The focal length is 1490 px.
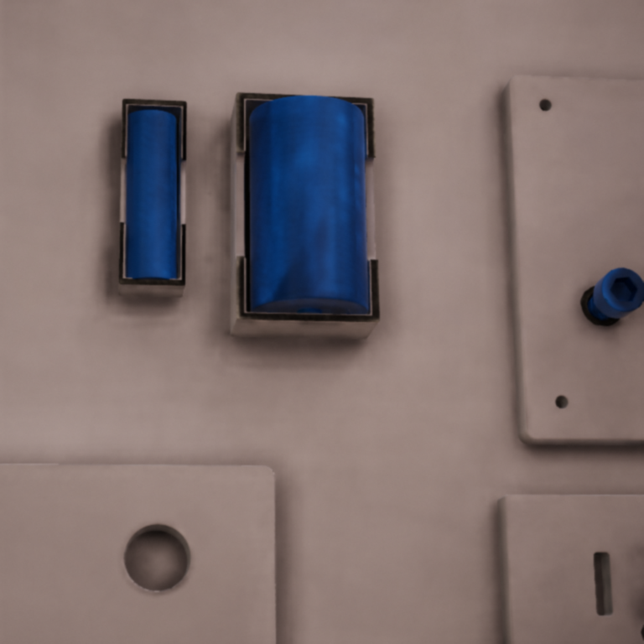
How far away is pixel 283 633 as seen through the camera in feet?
1.322

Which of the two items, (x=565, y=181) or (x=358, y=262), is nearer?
(x=358, y=262)

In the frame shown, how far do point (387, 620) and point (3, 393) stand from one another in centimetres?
12.2

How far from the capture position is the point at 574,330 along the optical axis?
0.427m

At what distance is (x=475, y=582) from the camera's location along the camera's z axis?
0.414 metres

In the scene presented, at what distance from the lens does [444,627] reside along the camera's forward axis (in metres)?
0.410

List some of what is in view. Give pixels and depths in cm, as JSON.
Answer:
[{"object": "large blue cylinder", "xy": [308, 241], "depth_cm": 39.7}, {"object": "small blue cylinder", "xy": [620, 302], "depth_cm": 41.1}, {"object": "thin blue cylinder", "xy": [152, 219], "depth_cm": 41.1}]

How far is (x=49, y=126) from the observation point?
0.428 meters

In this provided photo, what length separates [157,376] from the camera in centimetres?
41.5

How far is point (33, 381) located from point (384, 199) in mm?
114

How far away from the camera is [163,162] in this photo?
0.416m

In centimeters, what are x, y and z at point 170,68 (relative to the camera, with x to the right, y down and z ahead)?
(-4.5, -7.5, 43.8)

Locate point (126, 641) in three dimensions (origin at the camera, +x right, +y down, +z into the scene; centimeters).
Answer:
(-5.1, 8.2, 38.4)

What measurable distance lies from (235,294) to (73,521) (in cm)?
7.5

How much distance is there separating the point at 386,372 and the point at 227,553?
2.81 inches

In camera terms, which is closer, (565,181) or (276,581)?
(276,581)

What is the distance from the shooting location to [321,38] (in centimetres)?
44.7
